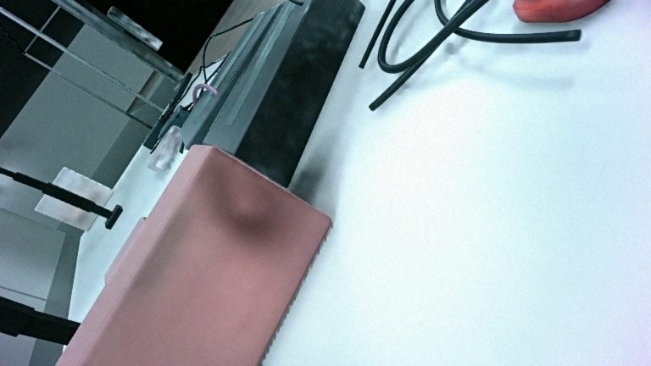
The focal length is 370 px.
I'm trying to figure out if pixel (x=511, y=8) or pixel (x=173, y=12) is closer to the camera. Which?
a) pixel (x=511, y=8)
b) pixel (x=173, y=12)
Answer: a
depth from camera for the pink box at (x=198, y=233)
a) 20.7 centimetres
b) 13.7 centimetres
Answer: a
Please verify whether the lens is less than 87 centimetres from pixel (x=191, y=127).
a) Yes
b) No
Answer: a
Checking: how far is pixel (x=292, y=113) from the pink box at (x=198, y=233)?
a) 25.5 centimetres
b) 16.9 centimetres
c) 11.2 centimetres
Answer: b
quick q: pixel (x=456, y=128) farther from cam than pixel (x=292, y=113)?
a) Yes
b) No
Answer: b
how far is it pixel (x=191, y=127) to pixel (x=456, y=128)
a) 39.5 centimetres
b) 83.9 centimetres
Answer: a
Can you measure pixel (x=511, y=8) to pixel (x=173, y=12)?
a) 55.1 centimetres
b) 159.3 centimetres
c) 93.7 centimetres
d) 270.7 centimetres
Answer: b
Between pixel (x=528, y=93) and pixel (x=281, y=302), what's closest to the camera?
a) pixel (x=528, y=93)
b) pixel (x=281, y=302)
Answer: a
